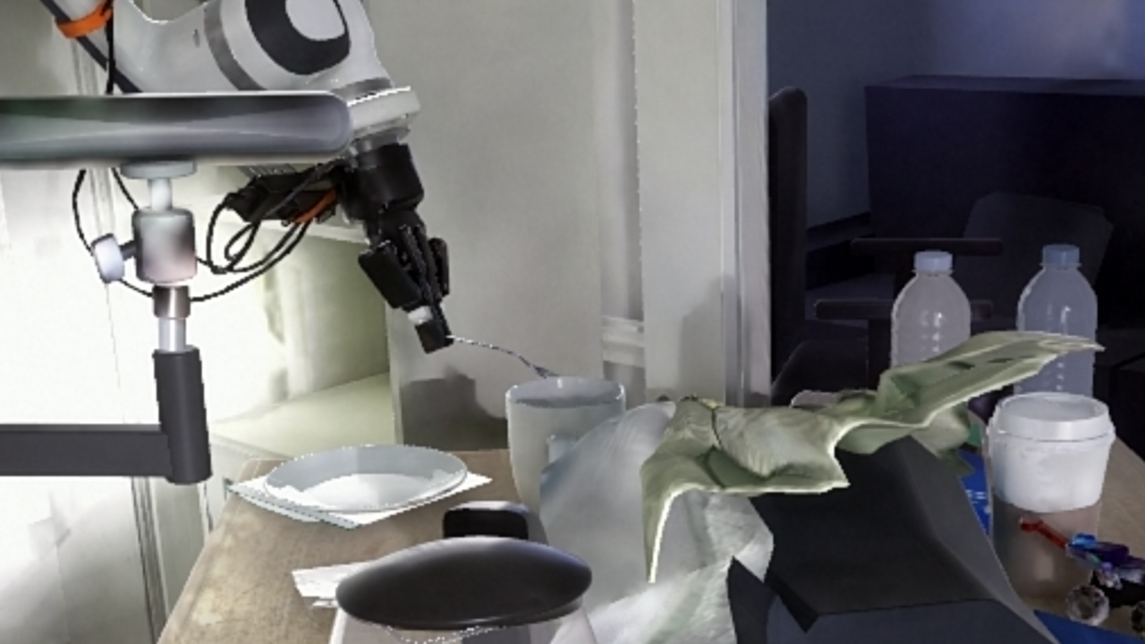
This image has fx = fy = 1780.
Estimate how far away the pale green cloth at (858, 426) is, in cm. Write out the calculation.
Actual span: about 23.4 cm
Opposite edges: (642, 500), (1101, 344)
Apparent span = sqrt((1101 - 642)^2 + (500 - 344)^2) = 485 px
Distance from the camera = focal length * actual span / apparent span = 1780 * 23.4 / 485 = 85.9 cm
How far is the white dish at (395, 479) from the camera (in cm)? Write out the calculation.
Actual span: about 17.2 cm
Opposite edges: (263, 489), (466, 469)
Apparent span = sqrt((466 - 263)^2 + (489 - 469)^2) = 204 px
Distance from the camera = focal length * actual span / apparent span = 1780 * 17.2 / 204 = 150.1 cm
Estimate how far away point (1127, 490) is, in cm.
147.1
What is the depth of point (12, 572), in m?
2.074
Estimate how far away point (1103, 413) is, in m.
1.229
